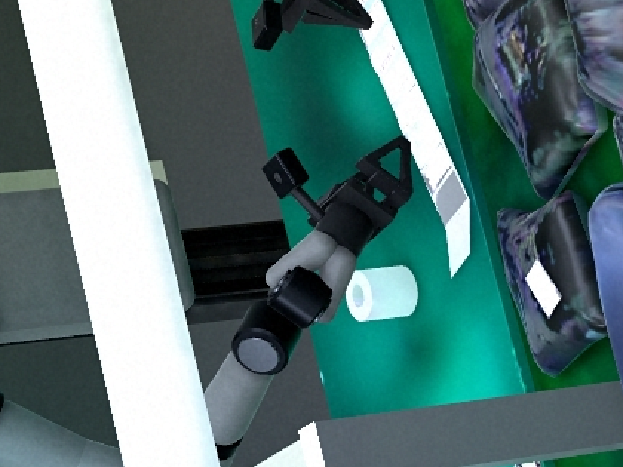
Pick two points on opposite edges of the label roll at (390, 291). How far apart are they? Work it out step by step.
Real size ≈ 8.2 cm
Edge pixels: (345, 297), (416, 289)
Size in the image = sqrt((416 - 345)^2 + (297 - 289)^2) = 71 px
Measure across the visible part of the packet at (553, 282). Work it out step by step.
Real size ≈ 16.9 cm
Edge pixels: (540, 207), (568, 364)
Size in the image = sqrt((568 - 540)^2 + (364 - 207)^2) = 159 px
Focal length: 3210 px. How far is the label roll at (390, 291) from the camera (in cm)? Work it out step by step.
Distance = focal length * real size / size in the image = 3210 * 8.2 / 71 = 370.7 cm
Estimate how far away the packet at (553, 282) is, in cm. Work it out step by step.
Distance = focal length * real size / size in the image = 3210 * 16.9 / 159 = 341.2 cm
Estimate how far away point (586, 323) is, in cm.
331.5
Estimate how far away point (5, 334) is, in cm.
376.7
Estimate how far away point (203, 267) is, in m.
4.02
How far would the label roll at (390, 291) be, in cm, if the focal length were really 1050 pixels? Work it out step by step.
Distance = focal length * real size / size in the image = 1050 * 8.2 / 71 = 121.3 cm
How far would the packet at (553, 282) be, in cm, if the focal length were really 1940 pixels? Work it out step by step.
Distance = focal length * real size / size in the image = 1940 * 16.9 / 159 = 206.2 cm
